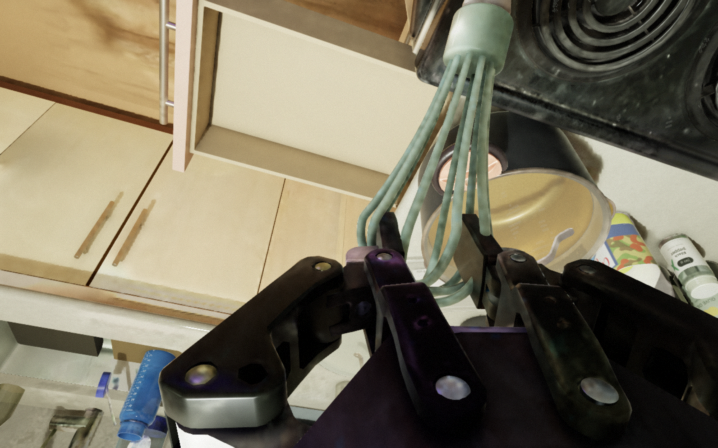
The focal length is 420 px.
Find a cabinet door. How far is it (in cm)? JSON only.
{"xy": [87, 204], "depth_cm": 117.2}
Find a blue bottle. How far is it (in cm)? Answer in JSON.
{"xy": [153, 361], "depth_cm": 125.0}
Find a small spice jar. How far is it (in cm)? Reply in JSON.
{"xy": [674, 248], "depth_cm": 69.2}
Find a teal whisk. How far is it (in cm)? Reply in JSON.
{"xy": [469, 39], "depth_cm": 16.2}
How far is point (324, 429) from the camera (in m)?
0.074
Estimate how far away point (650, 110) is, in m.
0.503
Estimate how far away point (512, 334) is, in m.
0.099
